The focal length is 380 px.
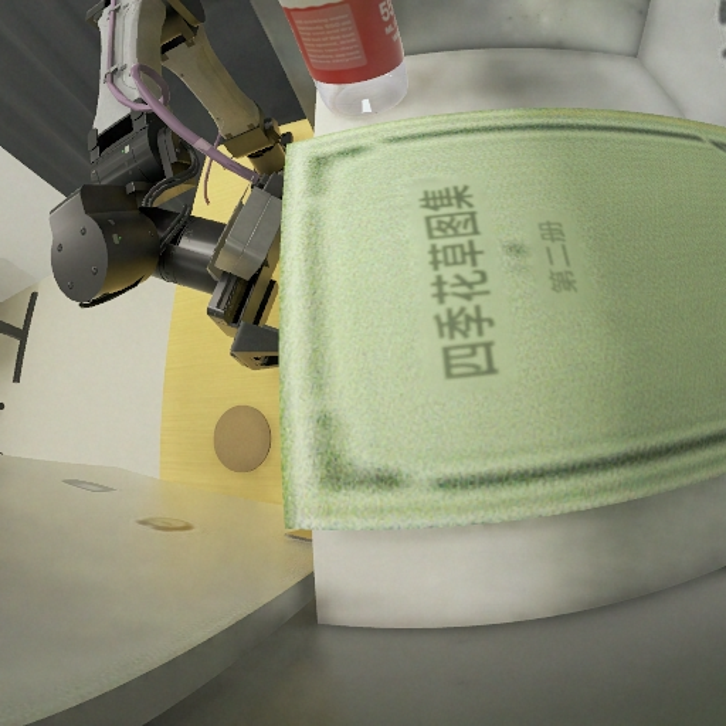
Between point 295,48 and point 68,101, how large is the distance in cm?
141.9

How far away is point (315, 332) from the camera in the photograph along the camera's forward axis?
0.131 metres

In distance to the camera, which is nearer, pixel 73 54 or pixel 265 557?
pixel 265 557

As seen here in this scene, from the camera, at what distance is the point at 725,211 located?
104 millimetres

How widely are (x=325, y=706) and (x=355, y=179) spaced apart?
0.190 metres

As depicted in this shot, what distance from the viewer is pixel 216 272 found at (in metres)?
0.227

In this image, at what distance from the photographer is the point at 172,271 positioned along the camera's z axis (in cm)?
25.2

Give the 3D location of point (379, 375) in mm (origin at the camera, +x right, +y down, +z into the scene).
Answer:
(5, 4, 122)

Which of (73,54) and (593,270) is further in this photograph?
(73,54)

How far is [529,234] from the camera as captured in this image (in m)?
0.122

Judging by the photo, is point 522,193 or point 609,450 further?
point 522,193

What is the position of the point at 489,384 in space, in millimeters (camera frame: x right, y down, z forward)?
(40, 7, 113)

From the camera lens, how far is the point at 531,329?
0.374ft

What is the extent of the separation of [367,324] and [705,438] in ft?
0.420

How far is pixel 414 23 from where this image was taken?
19.6 centimetres

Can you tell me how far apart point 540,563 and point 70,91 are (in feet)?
5.482

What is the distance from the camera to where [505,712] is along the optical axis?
65 mm
